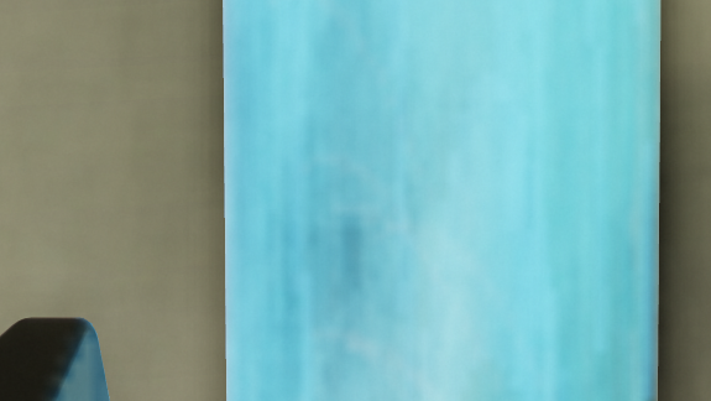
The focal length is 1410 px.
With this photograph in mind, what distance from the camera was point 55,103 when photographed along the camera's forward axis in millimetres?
126

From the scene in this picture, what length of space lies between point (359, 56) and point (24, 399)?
0.03 meters

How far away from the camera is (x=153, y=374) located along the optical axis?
127 millimetres

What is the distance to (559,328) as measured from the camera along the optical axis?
93 millimetres

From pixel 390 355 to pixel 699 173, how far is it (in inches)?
1.70

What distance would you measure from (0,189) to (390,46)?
5.0 centimetres

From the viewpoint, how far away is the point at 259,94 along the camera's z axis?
3.84 inches

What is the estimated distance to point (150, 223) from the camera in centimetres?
12.6

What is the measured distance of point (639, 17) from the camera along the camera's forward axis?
0.10 metres

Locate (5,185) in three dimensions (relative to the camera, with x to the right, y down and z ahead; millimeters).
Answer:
(-31, -1, 127)

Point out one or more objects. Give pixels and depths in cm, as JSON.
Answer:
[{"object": "large blue cylinder", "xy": [417, 293], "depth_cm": 9.2}]

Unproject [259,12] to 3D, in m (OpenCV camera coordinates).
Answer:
(-0.007, -0.013, 0.097)

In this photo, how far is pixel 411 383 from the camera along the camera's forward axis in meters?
0.09

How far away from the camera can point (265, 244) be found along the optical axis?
9.8cm

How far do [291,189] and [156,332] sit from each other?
0.04 metres

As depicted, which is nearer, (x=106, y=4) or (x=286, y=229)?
(x=286, y=229)

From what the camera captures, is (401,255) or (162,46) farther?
(162,46)
